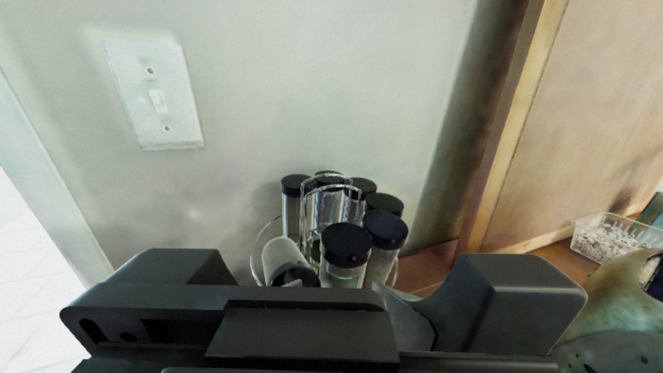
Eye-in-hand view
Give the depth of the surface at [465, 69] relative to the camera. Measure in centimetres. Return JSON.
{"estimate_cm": 36.2}
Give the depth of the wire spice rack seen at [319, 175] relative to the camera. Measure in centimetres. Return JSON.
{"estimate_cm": 22.5}
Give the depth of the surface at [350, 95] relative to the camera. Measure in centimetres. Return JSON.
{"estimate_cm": 31.0}
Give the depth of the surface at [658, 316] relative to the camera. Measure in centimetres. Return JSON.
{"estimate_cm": 18.8}
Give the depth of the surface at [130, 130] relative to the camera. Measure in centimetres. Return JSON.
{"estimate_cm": 23.9}
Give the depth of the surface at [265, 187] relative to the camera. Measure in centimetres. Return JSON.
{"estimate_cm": 32.6}
